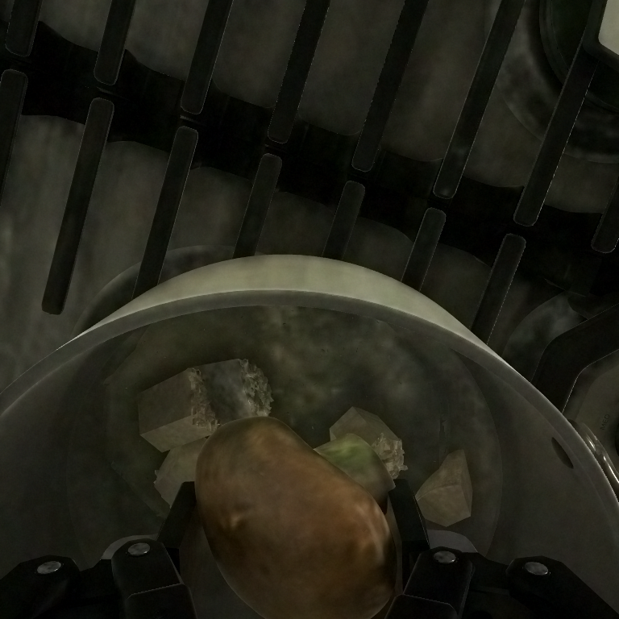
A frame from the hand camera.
How far left or right of the fingertips is the hob grate at 339,151?
Answer: 18 millimeters to the right
Looking down the gripper's axis, how far ahead of the tips is the hob grate at 339,151?
Answer: around 107 millimeters
